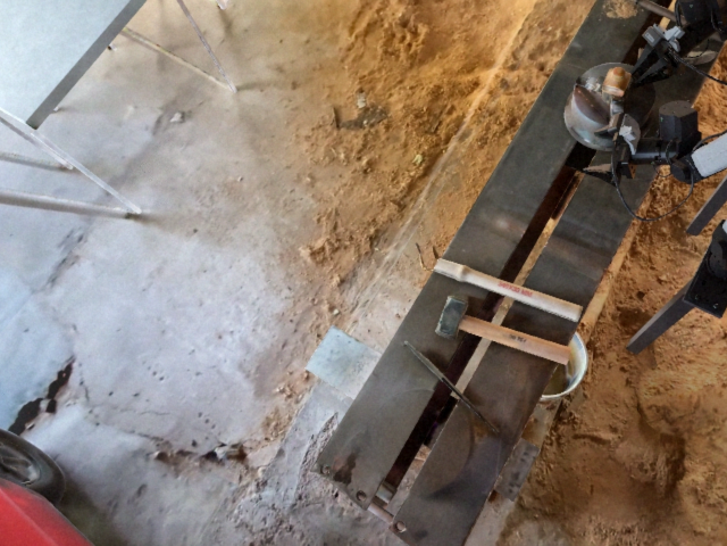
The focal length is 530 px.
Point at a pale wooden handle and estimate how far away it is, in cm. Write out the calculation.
Pixel: (476, 279)
Opposite edges: (436, 264), (580, 314)
Span in pixels = √((580 − 436)² + (314 − 264)²) = 152 px
Physical span ≈ 33.2 cm
Depth = focal length × physical span ÷ span in pixels = 530 × 33.2 ÷ 152 = 115.8 cm
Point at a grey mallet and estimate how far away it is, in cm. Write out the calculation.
Pixel: (451, 319)
Opposite edges: (441, 313), (567, 361)
Span in pixels = √((567 − 441)² + (361 − 313)²) = 135 px
Physical span ≈ 28.0 cm
Depth = focal length × physical span ÷ span in pixels = 530 × 28.0 ÷ 135 = 109.9 cm
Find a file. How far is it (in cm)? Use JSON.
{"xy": [442, 375], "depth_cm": 114.5}
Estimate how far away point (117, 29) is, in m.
2.008
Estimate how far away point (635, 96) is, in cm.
121.9
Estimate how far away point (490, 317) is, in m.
1.416
